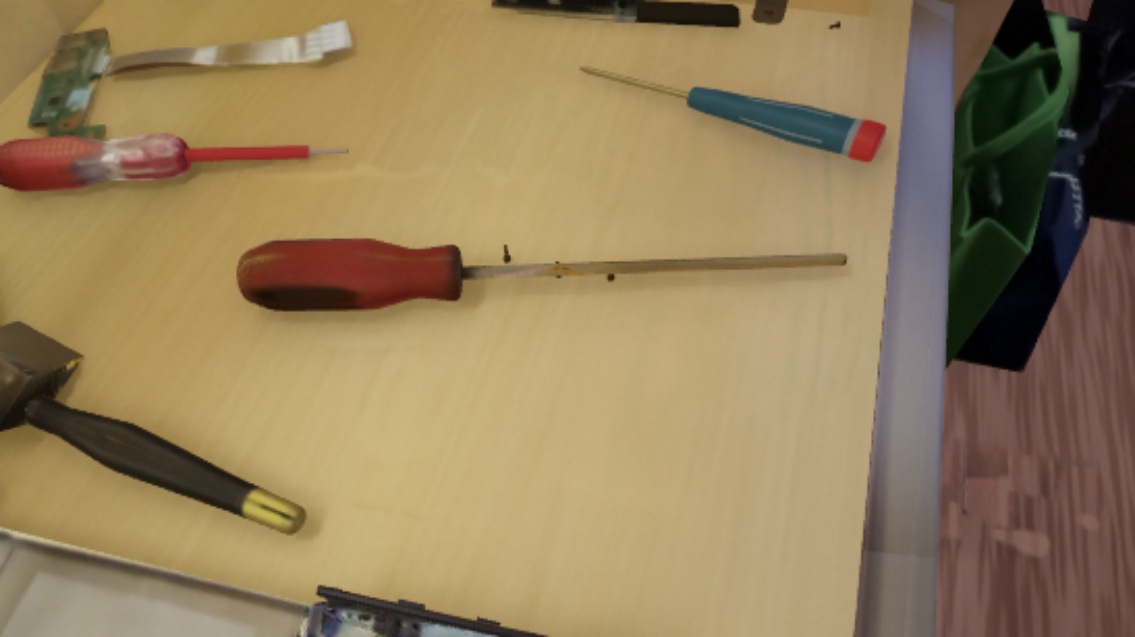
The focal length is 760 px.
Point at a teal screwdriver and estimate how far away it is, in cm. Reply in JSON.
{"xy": [868, 142], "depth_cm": 30.1}
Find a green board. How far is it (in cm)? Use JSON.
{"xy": [63, 98], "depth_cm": 38.5}
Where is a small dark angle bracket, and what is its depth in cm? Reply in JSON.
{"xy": [777, 1], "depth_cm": 37.5}
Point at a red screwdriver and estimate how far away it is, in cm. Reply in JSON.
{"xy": [50, 162], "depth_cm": 33.4}
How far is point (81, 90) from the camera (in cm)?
38.8
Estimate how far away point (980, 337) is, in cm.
143.1
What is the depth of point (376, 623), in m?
0.22
